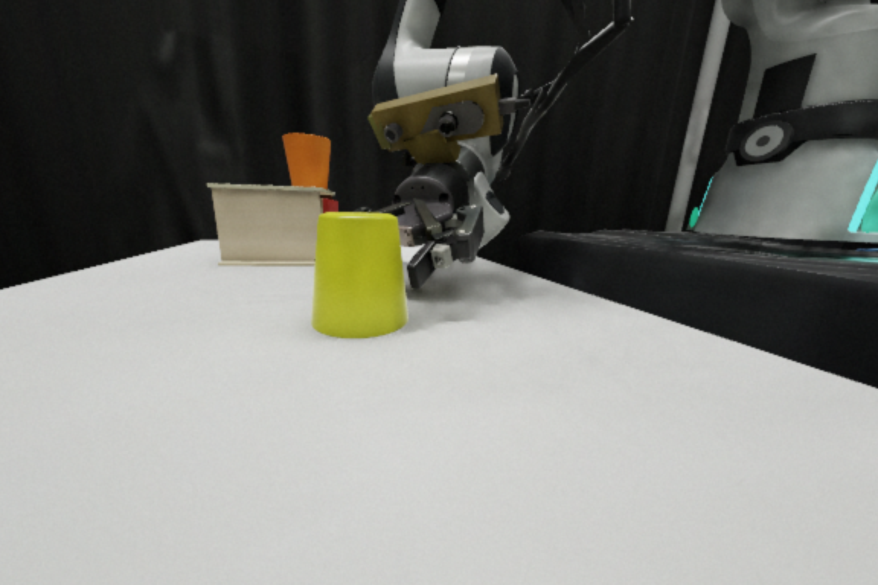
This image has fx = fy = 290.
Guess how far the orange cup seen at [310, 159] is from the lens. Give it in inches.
18.5 inches

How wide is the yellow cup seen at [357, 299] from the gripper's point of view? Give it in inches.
2.5 inches

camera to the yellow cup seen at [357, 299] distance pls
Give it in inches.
7.7 inches

